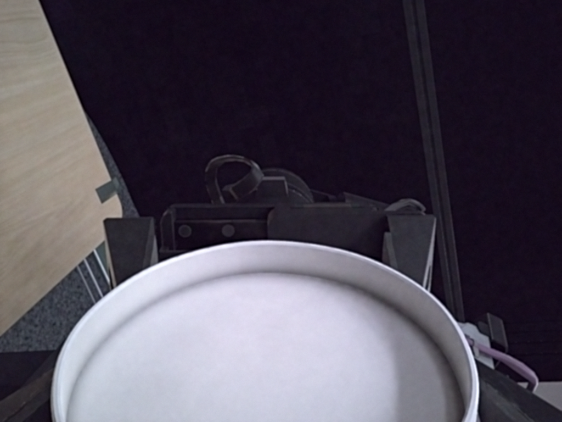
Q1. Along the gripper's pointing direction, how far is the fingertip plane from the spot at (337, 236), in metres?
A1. 0.121

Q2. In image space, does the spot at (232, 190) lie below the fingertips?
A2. no

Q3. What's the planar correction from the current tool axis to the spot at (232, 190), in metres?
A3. 0.018 to the left and 0.030 down

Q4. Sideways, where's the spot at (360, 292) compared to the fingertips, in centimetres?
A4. 1.9 to the right

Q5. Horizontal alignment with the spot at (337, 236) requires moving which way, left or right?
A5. right

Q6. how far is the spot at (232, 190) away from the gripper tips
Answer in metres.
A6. 0.166

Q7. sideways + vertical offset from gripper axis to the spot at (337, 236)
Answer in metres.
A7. 0.030 to the right and 0.034 down

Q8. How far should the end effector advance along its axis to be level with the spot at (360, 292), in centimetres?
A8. 0.9

